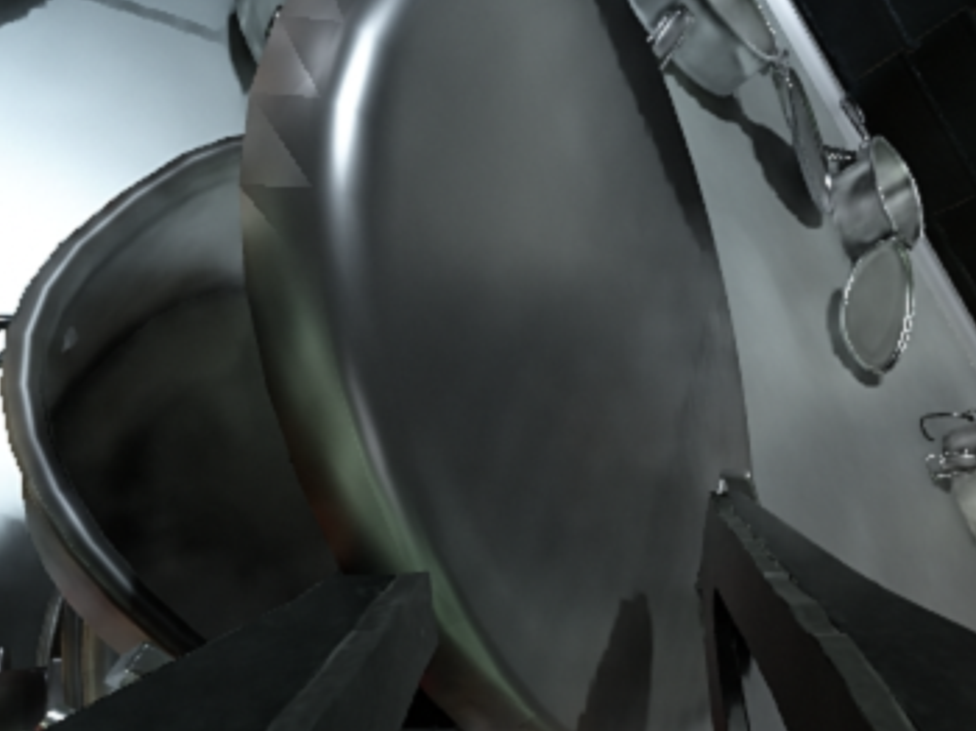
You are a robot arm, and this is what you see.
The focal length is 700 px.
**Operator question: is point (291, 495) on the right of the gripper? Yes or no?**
no

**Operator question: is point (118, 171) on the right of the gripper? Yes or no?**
no

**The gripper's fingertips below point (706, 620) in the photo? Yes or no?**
No.

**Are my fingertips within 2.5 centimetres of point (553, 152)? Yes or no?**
no

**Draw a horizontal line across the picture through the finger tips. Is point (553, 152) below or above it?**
Point (553, 152) appears above the finger tips in the picture.

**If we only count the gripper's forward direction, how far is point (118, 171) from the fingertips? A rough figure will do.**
26 centimetres along the approach axis.

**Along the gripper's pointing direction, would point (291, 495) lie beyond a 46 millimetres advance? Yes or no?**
yes

